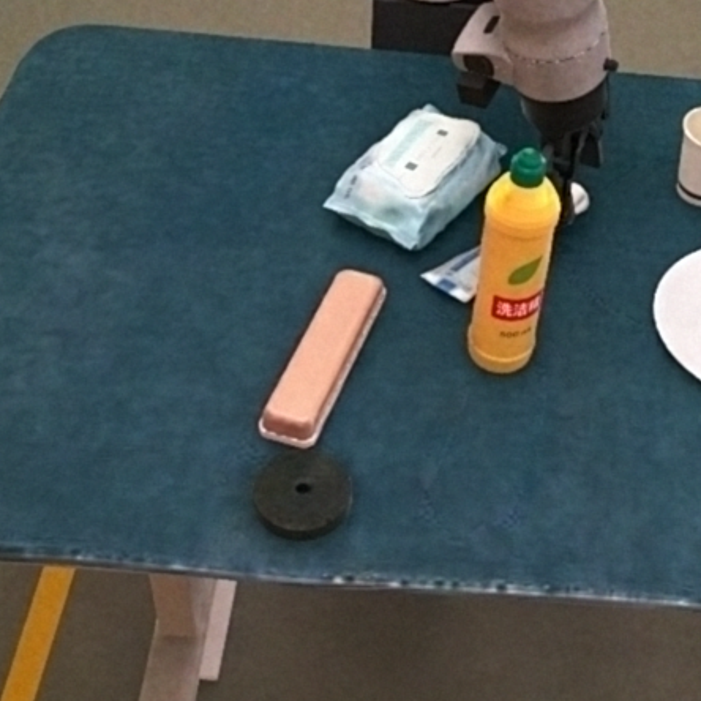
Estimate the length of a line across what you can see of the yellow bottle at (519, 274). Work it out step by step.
Physical size ≈ 5.6 cm
Endpoints: (480, 269), (544, 278)
Size in pixels = √((544 - 480)² + (278 - 269)²) = 65 px
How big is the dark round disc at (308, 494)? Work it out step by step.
Physical size ≈ 8.0 cm
Endpoints: (252, 494), (352, 494)
Size in pixels = 352 - 252 = 100 px
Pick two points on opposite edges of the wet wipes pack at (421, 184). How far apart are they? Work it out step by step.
Physical size ≈ 10.6 cm
Endpoints: (380, 141), (453, 217)
Size in pixels = √((453 - 380)² + (217 - 141)²) = 105 px
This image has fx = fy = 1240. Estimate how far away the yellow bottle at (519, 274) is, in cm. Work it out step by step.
Depth = focal length × physical size / size in pixels = 1240 × 5.6 / 65 = 106.8 cm
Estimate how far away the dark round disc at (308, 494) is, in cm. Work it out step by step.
Depth = focal length × physical size / size in pixels = 1240 × 8.0 / 100 = 99.2 cm
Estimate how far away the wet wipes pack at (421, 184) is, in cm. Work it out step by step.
Depth = focal length × physical size / size in pixels = 1240 × 10.6 / 105 = 125.2 cm
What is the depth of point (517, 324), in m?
1.094
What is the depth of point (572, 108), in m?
1.049
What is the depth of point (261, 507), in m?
1.003
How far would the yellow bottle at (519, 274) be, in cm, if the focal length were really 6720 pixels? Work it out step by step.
Depth = focal length × physical size / size in pixels = 6720 × 5.6 / 65 = 579.0 cm
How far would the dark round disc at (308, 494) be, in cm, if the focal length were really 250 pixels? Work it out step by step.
Depth = focal length × physical size / size in pixels = 250 × 8.0 / 100 = 20.0 cm
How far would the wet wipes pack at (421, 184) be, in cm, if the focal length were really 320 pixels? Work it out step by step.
Depth = focal length × physical size / size in pixels = 320 × 10.6 / 105 = 32.3 cm
